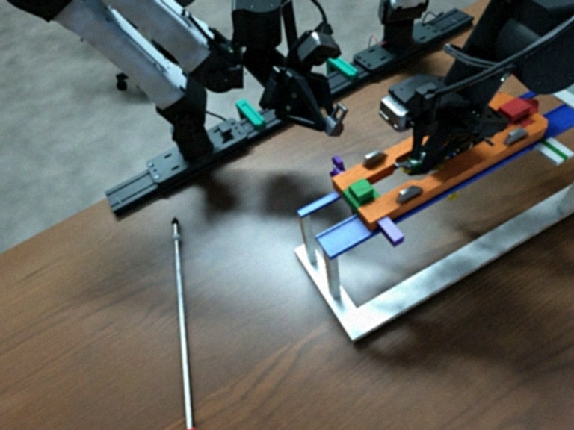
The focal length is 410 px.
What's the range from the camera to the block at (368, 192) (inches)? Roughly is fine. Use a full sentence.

In camera coordinates, the block at (368, 192) has a depth of 19 inches.

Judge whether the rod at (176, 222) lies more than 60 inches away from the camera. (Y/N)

N

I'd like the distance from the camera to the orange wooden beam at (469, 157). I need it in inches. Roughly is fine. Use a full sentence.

From the lens, the orange wooden beam at (469, 157) is about 20 inches away.

